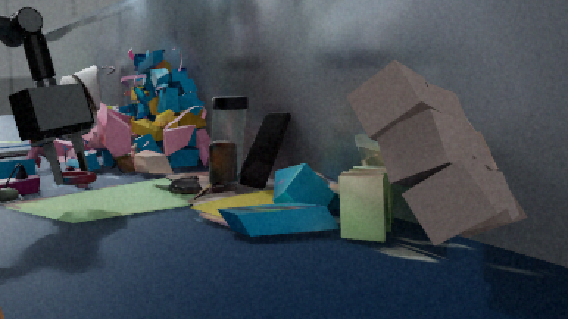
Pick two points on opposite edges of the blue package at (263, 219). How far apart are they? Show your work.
Physical size ≈ 15.2 cm
Opposite edges: (226, 223), (331, 214)
Size in the image = sqrt((331 - 226)^2 + (223 - 214)^2) = 105 px
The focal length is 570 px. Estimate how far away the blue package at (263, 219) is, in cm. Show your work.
Depth = focal length * physical size / size in the image = 570 * 15.2 / 105 = 82.5 cm
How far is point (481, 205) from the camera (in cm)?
57.4
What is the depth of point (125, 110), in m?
1.607
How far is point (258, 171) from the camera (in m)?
1.117
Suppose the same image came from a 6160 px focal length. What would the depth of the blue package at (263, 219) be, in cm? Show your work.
Depth = focal length * physical size / size in the image = 6160 * 15.2 / 105 = 891.7 cm
